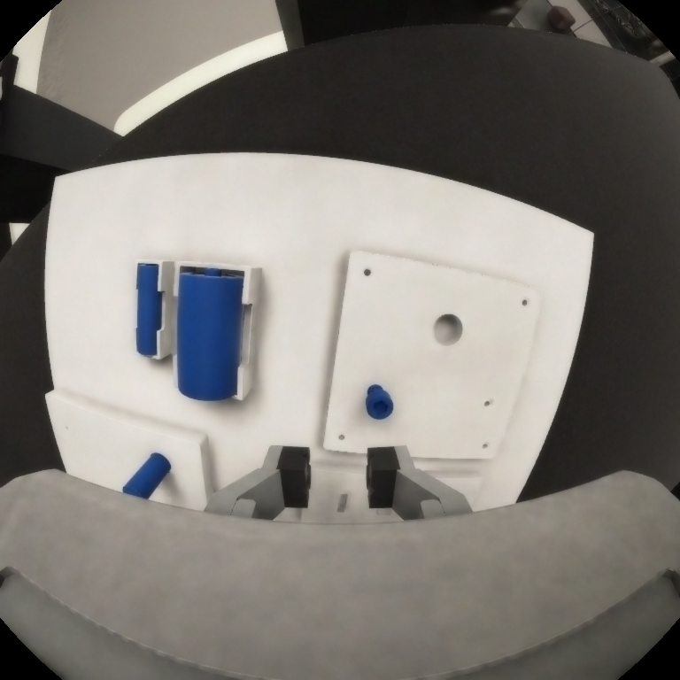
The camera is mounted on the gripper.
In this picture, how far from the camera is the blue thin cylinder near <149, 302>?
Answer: roughly 0.138 metres
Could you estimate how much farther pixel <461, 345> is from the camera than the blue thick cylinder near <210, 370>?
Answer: roughly 0.022 metres
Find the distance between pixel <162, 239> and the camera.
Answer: roughly 0.145 metres
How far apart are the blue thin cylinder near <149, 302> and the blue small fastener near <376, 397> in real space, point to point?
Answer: roughly 0.127 metres
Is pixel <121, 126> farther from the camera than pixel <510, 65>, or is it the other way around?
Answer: pixel <121, 126>
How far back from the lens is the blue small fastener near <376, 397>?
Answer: roughly 0.135 metres
